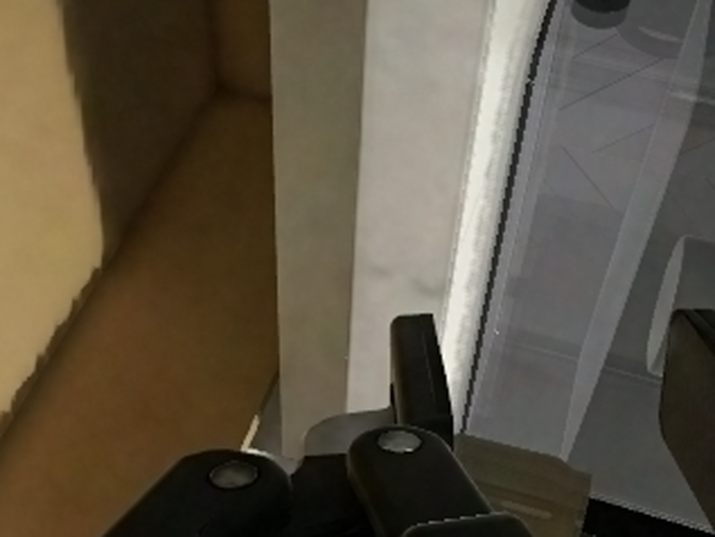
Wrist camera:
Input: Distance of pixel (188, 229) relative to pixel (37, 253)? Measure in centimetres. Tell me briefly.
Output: Roughly 12.5 cm in a straight line.
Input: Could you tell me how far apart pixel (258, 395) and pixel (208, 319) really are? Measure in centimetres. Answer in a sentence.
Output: The distance is about 6.0 cm.
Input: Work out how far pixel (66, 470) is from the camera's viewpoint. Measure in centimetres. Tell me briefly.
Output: 53.1 cm from the camera.
